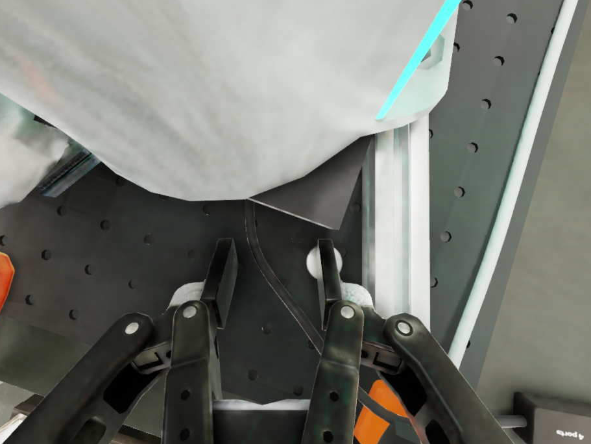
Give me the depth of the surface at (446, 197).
Approximately 155 mm.

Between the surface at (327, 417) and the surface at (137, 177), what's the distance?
Around 95 mm, point to point.

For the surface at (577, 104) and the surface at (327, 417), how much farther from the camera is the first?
Approximately 93 mm.

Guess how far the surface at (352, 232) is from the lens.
155 mm, roughly.

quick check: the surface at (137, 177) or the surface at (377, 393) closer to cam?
The surface at (137, 177), I think.

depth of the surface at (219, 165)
About 83 mm from the camera.

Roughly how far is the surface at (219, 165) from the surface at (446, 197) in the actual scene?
Straight line: 127 mm.

